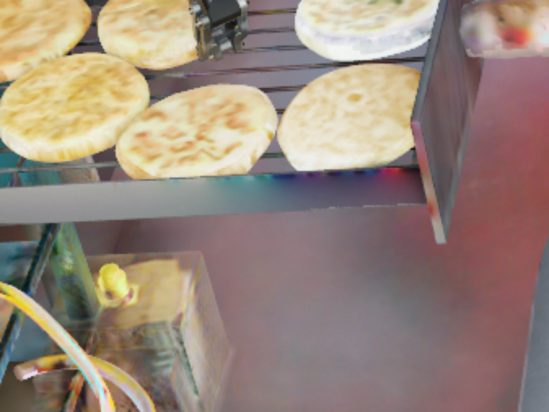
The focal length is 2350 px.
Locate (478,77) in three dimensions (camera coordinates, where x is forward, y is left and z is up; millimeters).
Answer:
(1779, -154, 97)

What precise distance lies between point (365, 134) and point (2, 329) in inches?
30.14

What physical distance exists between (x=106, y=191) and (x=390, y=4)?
27.3 cm

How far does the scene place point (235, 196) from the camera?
5.483 ft

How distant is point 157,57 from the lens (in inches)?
71.60

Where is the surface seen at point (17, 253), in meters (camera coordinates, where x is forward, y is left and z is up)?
(2.443, 0.268, -0.049)

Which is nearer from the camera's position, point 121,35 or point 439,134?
point 439,134

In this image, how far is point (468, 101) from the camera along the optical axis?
1739mm

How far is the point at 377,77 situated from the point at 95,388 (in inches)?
25.97

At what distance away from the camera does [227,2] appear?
5.635 feet

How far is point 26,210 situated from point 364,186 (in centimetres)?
25.5

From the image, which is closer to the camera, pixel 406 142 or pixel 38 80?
pixel 406 142

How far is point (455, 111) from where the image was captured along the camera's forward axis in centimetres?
169.2

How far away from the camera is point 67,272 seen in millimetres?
2450

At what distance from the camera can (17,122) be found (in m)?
1.781

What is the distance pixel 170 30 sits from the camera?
1.831 m

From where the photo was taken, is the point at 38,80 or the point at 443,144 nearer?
the point at 443,144
